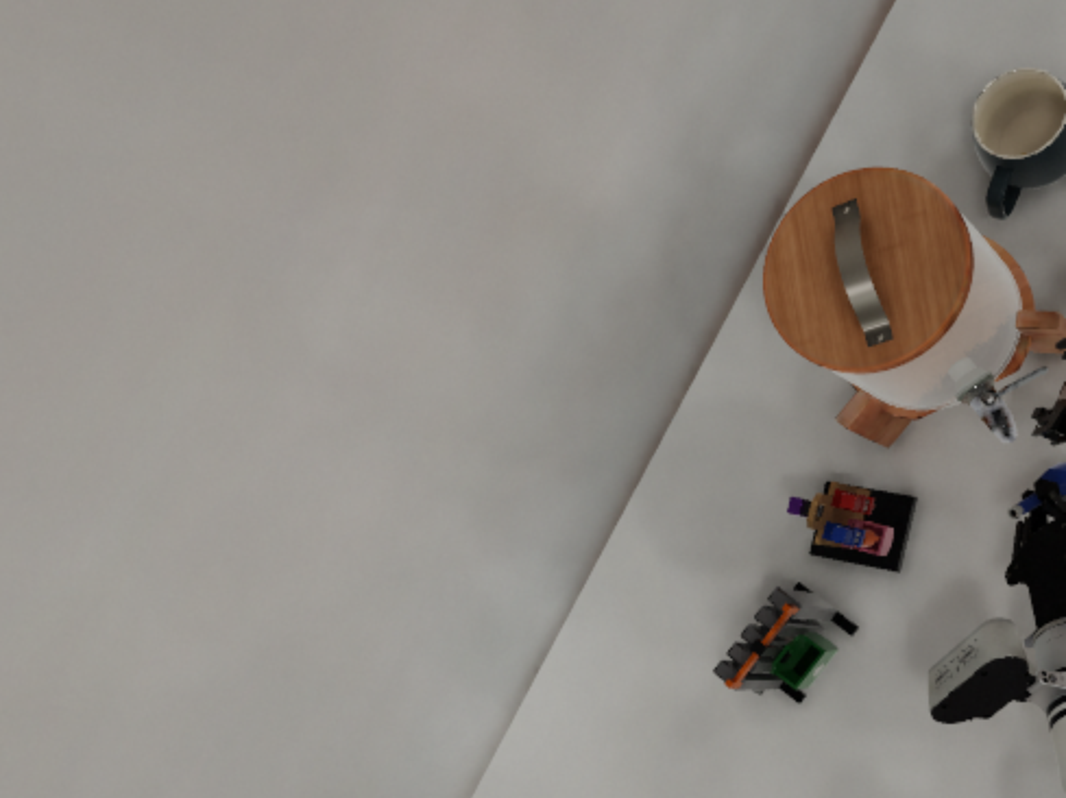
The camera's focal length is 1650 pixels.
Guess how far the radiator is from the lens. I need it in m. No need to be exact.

1.4 metres

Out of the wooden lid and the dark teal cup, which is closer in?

The wooden lid

